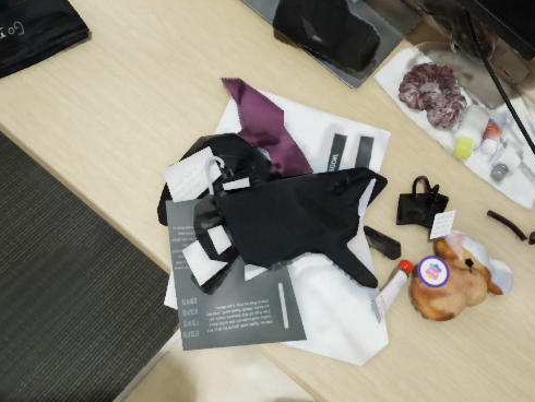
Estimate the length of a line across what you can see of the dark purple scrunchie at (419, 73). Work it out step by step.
Physical span ≈ 10.0 cm
Edge pixels: (409, 72), (465, 114)
Span in pixels = √((465 − 409)² + (114 − 72)²) = 70 px
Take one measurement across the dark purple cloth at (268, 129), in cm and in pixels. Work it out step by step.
Physical span ≈ 14.6 cm
Edge pixels: (229, 93), (314, 172)
Span in pixels = √((314 − 229)² + (172 − 93)²) = 116 px
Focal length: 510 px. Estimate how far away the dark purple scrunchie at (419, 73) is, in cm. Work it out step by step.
Depth = focal length × physical span ÷ span in pixels = 510 × 10.0 ÷ 70 = 72.9 cm
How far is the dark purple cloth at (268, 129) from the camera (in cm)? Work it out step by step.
Depth = focal length × physical span ÷ span in pixels = 510 × 14.6 ÷ 116 = 64.2 cm
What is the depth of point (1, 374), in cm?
112.2
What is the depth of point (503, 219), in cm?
66.5
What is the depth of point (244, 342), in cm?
52.7
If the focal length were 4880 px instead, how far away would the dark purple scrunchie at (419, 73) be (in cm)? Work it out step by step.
Depth = focal length × physical span ÷ span in pixels = 4880 × 10.0 ÷ 70 = 697.1 cm
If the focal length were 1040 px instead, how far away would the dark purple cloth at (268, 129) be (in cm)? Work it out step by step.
Depth = focal length × physical span ÷ span in pixels = 1040 × 14.6 ÷ 116 = 130.9 cm
